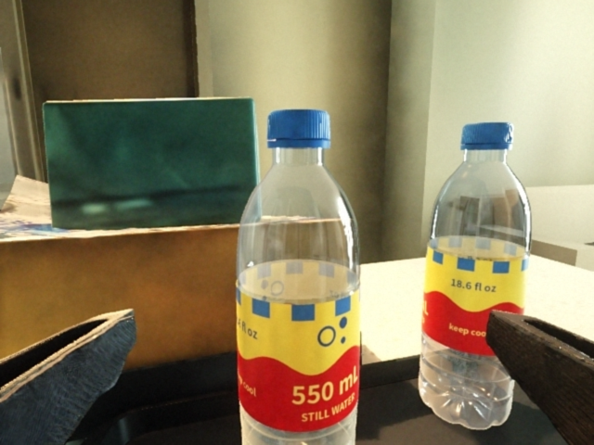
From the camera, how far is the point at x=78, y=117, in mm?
303
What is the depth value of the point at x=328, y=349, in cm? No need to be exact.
17
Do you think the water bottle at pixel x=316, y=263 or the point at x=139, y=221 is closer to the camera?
water bottle at pixel x=316, y=263
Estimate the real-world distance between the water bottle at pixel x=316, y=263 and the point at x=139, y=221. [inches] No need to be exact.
8
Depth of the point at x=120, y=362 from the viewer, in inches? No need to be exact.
4
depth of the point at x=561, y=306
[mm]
464
